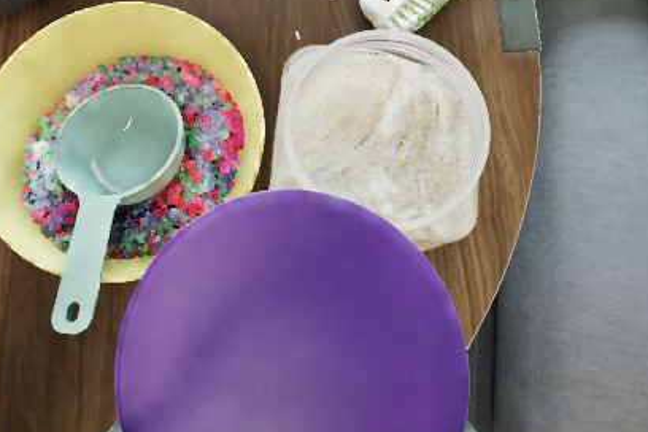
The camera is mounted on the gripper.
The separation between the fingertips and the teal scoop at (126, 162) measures 0.23 metres.
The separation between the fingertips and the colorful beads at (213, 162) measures 0.21 metres.
